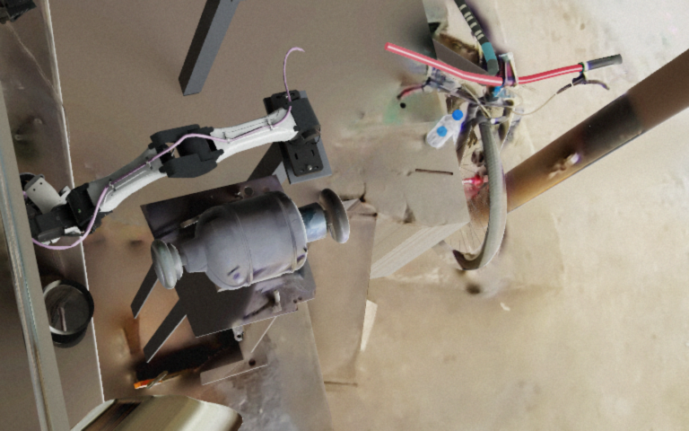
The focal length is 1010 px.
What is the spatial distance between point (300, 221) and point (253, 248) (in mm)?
111

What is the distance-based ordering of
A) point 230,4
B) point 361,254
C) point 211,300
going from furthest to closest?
1. point 361,254
2. point 230,4
3. point 211,300

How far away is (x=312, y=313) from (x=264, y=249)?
1505 mm

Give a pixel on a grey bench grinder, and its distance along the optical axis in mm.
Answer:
[229,277], 1976 mm

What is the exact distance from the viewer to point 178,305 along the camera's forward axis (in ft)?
7.34

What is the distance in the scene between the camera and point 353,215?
313.4cm

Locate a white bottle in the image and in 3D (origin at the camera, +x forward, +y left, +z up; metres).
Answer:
(439, 139), at (3.228, -0.303, 0.243)

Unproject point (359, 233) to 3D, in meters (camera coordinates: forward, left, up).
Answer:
(3.202, -0.047, -0.058)

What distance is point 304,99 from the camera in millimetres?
2156

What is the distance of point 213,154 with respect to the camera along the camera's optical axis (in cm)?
201.6

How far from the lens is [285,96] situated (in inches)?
89.84

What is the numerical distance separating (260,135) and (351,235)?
1157mm

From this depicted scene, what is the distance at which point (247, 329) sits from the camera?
2930 mm

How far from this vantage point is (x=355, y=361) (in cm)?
369.9

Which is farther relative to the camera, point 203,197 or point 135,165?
point 203,197

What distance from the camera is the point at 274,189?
225.9 cm

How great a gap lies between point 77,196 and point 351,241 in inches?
51.98

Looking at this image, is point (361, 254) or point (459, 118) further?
point (361, 254)

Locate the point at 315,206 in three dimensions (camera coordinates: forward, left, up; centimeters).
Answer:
(208.6, 6.0, 2.0)
